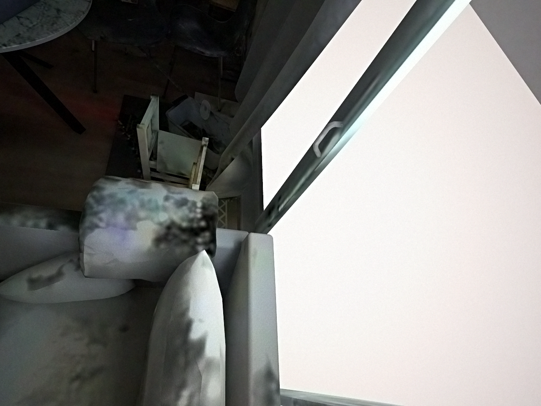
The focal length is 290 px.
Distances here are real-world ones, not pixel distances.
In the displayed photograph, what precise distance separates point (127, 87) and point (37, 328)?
167.0 centimetres

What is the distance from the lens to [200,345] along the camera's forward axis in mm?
818

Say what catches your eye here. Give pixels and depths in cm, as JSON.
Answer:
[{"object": "chair", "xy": [141, 16], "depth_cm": 183.0}]

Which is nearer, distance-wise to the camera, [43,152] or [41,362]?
[41,362]

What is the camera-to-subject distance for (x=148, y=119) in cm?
136.8

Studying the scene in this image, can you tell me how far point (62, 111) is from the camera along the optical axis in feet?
5.504

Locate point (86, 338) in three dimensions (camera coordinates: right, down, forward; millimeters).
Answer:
(-637, 469, 1004)

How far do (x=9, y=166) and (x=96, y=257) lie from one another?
1.068 m

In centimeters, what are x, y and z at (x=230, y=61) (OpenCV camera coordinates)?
(-36.0, -127.6, 261.7)

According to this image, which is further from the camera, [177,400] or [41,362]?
[41,362]

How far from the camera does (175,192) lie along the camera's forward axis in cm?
113.0

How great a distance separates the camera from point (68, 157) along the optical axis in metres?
1.677

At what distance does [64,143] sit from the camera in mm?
1711

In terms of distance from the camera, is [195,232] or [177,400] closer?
[177,400]

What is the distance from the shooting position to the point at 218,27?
202.7cm

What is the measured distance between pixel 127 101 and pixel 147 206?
1310 millimetres

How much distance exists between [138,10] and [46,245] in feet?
5.201

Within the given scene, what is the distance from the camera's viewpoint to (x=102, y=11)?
1747mm
